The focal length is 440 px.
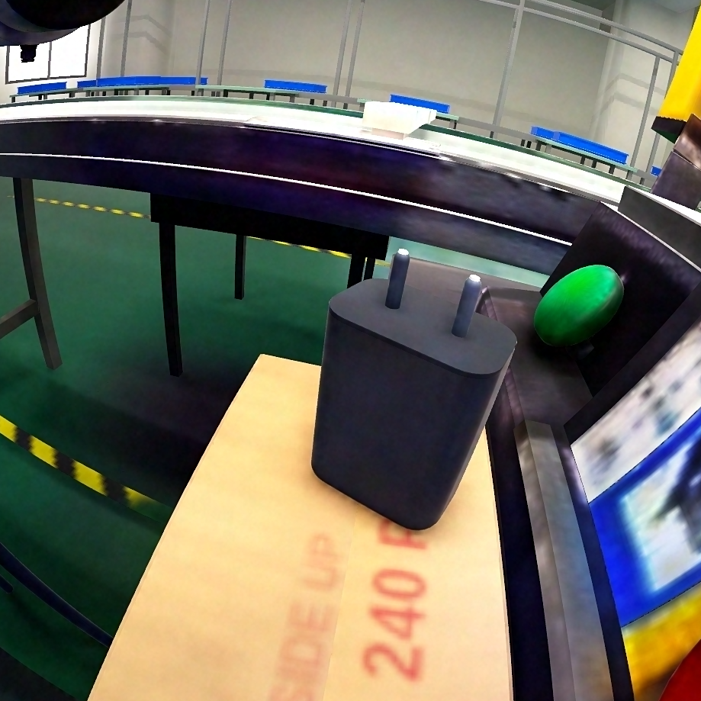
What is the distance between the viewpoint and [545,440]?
0.11 m

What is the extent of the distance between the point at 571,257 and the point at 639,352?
9.0 centimetres

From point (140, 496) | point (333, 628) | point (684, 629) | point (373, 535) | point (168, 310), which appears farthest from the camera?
point (168, 310)

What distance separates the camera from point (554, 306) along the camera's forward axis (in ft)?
0.47

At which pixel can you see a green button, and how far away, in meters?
(564, 311), 0.139 meters

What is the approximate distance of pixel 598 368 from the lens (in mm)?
133

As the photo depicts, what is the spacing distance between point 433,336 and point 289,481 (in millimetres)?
54

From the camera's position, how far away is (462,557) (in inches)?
3.68

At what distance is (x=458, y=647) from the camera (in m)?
0.07

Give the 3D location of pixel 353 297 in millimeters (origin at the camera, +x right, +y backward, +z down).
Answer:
(1, -90, -11)

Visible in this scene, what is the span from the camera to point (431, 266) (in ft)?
0.89

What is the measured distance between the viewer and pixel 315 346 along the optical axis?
58.23 inches

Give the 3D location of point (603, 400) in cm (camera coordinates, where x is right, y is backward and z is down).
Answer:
(7.0, -10.8, 1.5)

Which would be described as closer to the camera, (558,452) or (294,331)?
(558,452)

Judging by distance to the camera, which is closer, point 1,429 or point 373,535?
point 373,535

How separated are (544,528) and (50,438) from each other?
119.8cm

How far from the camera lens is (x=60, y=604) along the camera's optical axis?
1.441 feet

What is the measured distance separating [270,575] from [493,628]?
0.05 metres
